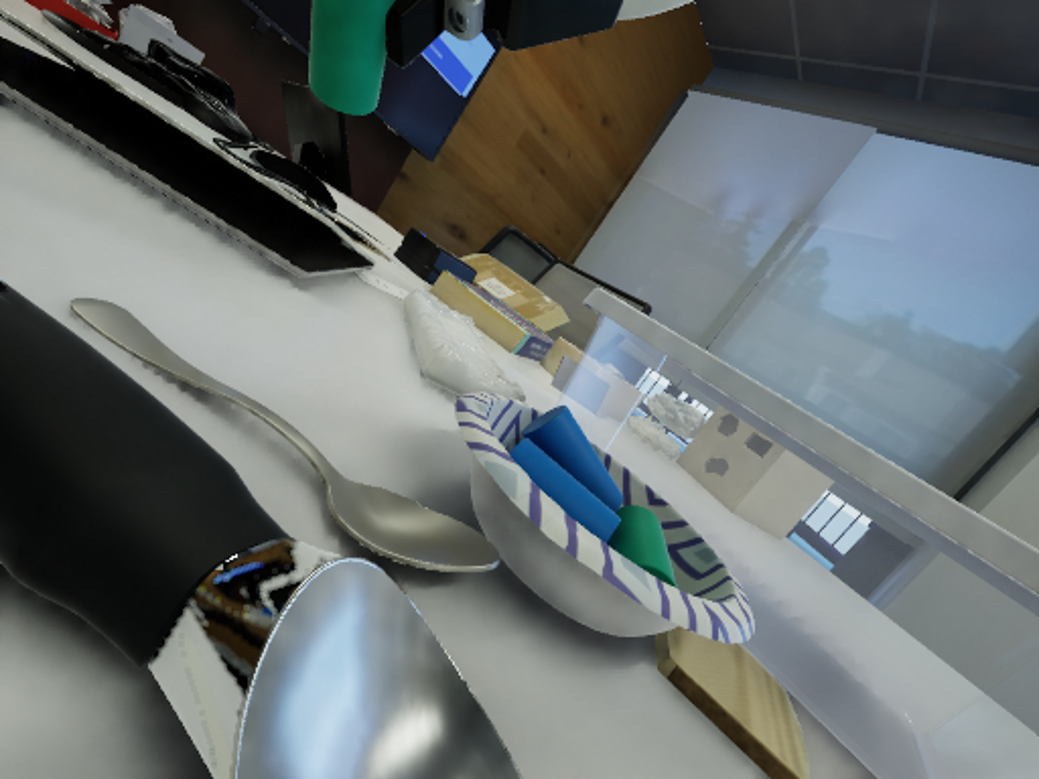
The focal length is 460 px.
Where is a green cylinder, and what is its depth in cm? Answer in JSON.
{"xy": [341, 53], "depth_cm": 17.3}
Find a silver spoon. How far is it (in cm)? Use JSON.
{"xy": [453, 546], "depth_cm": 15.0}
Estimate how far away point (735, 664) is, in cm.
20.7
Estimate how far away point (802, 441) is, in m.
0.231
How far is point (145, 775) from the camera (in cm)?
6.9
